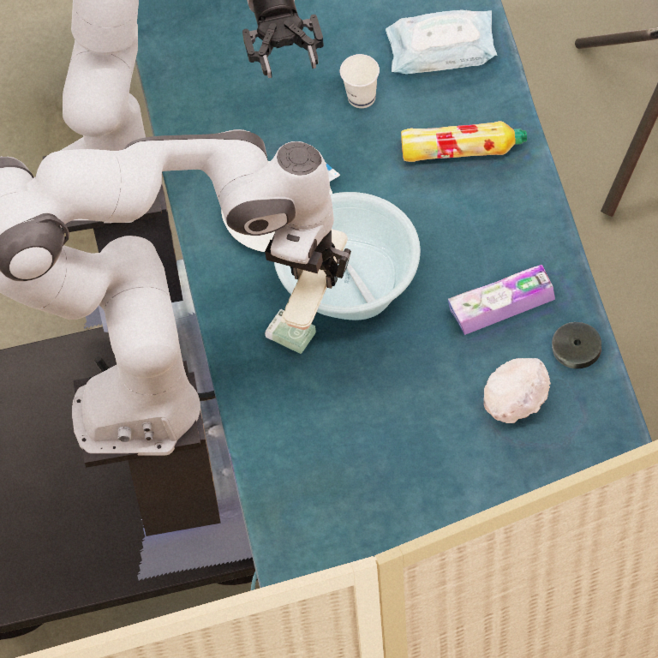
1. What's the depth of the beige long case at (310, 289) in this frame?
A. 4.21 metres
B. 2.66 metres
A.
2. What's the depth to the yellow bottle at (448, 145)?
A. 2.90 metres
B. 1.83 metres
C. 4.59 metres
C.
3. distance camera the white paper cup at (361, 74)
A. 2.28 metres
B. 4.71 metres
C. 1.10 metres
D. 9.75 metres
B.
4. How far is the purple toothpaste carton at (501, 302) from where the picture was taken?
A. 4.41 metres
B. 6.80 metres
C. 2.86 metres
D. 10.49 metres
A.
5. Give me the depth of the light blue wipes pack at (405, 37).
A. 4.75 metres
B. 2.42 metres
A.
